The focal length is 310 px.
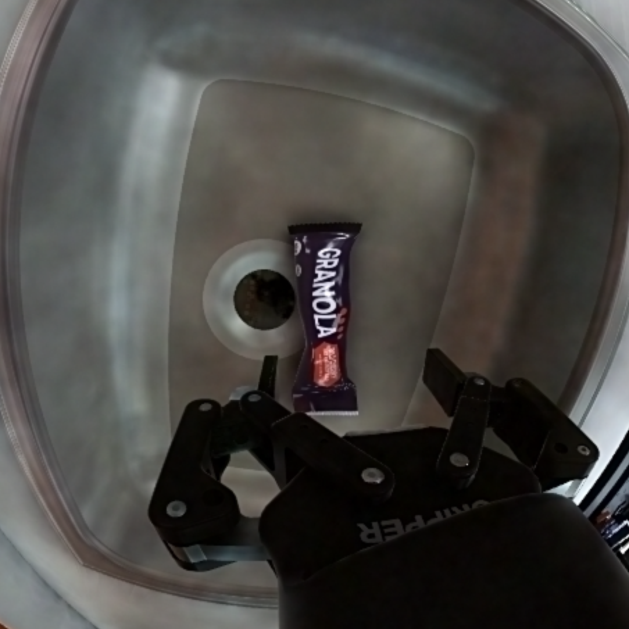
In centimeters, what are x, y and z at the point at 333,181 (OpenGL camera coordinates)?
(1.3, 9.0, -19.5)

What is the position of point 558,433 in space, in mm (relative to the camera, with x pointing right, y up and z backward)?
(85, -41, -79)

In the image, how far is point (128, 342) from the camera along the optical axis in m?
0.203

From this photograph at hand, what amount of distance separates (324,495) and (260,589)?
0.212m

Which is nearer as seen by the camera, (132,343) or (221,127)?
(221,127)

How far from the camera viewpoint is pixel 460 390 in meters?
0.126

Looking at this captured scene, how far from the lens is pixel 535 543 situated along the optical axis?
2.8 cm

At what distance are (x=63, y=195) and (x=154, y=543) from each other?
0.273m

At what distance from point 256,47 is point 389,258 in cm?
18.0

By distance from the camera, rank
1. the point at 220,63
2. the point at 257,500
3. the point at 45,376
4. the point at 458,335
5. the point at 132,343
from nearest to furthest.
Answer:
the point at 45,376 → the point at 220,63 → the point at 132,343 → the point at 458,335 → the point at 257,500

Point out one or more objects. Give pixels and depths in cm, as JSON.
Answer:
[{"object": "purple snack bar", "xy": [333, 242], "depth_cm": 19.4}]

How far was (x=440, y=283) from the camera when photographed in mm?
223

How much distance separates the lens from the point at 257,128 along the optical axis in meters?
0.179

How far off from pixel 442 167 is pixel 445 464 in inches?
7.97

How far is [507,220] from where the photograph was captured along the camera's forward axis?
0.197 meters

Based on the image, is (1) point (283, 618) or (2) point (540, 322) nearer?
(1) point (283, 618)

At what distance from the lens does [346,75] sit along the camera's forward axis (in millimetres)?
168

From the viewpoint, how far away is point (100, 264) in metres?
0.166
